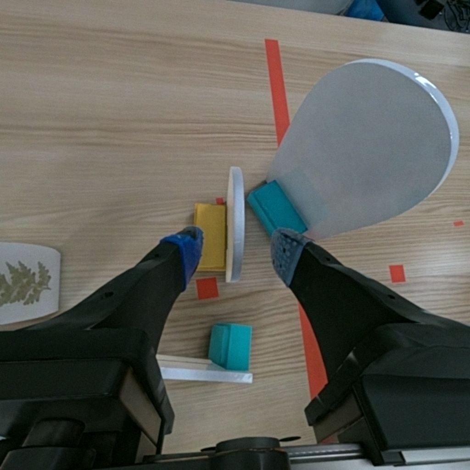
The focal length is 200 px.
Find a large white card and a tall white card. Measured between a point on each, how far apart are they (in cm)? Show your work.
Large white card: pixel (353, 169), depth ≈ 12.6 cm
Tall white card: pixel (230, 350), depth ≈ 15.3 cm
Offset in the image plane ≈ 15.2 cm
Depth offset = 15.3 - 12.6 = 2.7 cm
Total distance = sqrt(offset in the image plane^2 + depth offset^2) = sqrt(15.2^2 + 2.7^2) = 15.4 cm
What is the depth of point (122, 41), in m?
0.24
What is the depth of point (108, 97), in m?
0.23
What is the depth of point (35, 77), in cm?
21.9
